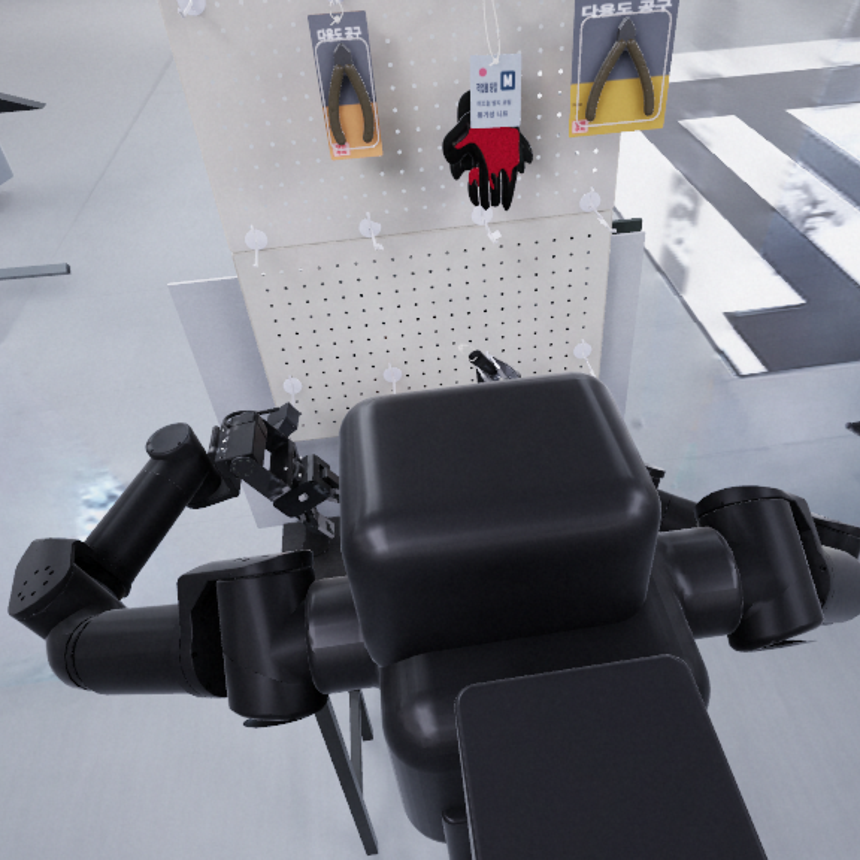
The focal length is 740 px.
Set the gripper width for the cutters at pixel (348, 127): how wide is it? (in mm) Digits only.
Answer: 68
